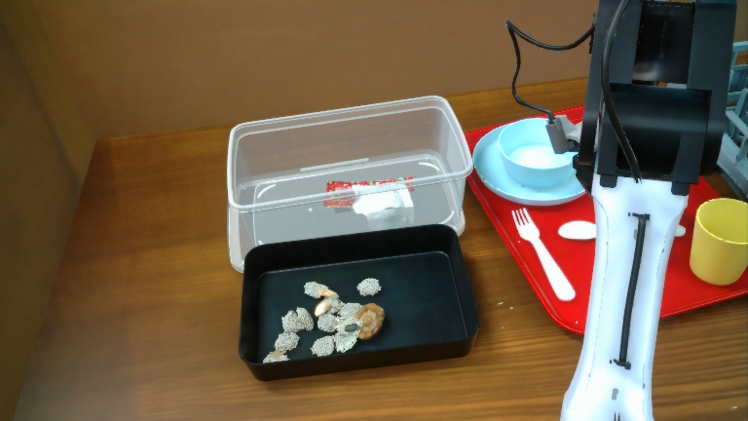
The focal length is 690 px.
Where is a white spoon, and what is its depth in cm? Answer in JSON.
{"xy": [580, 230], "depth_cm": 90.7}
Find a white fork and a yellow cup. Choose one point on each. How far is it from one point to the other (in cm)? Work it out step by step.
White fork: pixel (564, 292), depth ≈ 82.9 cm
Yellow cup: pixel (723, 250), depth ≈ 77.6 cm
Gap across the image ≈ 17.3 cm
Depth gap = 82.9 - 77.6 = 5.3 cm
Straight-line distance = √(gap across the image² + depth gap²) = √(17.3² + 5.3²) = 18.1 cm
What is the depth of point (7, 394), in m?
0.765
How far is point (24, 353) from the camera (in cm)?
81.6
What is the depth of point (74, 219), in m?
1.015
